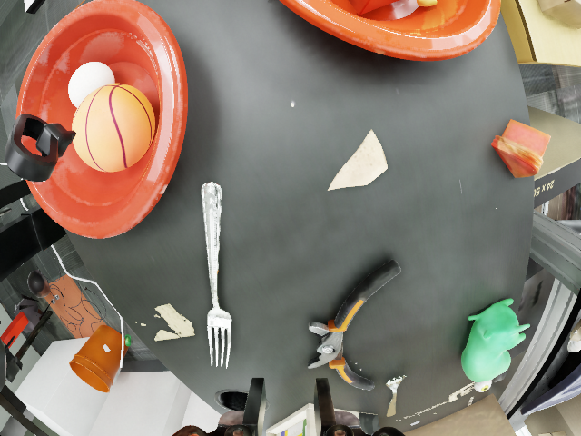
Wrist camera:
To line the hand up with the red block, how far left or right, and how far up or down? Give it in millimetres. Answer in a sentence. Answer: The planar move that aligns the end effector with the red block is 202 mm to the right and 161 mm up.
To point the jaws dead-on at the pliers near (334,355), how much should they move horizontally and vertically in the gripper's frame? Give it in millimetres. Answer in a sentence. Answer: The sideways and vertical offset from the gripper's axis to the pliers near (334,355) is 48 mm to the right and 61 mm down.
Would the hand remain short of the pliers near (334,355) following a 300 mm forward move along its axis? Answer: No
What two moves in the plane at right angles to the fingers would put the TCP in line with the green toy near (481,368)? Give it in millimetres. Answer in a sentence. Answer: Relative to where the gripper currently aims, the green toy near (481,368) lies 239 mm to the right and 98 mm down.
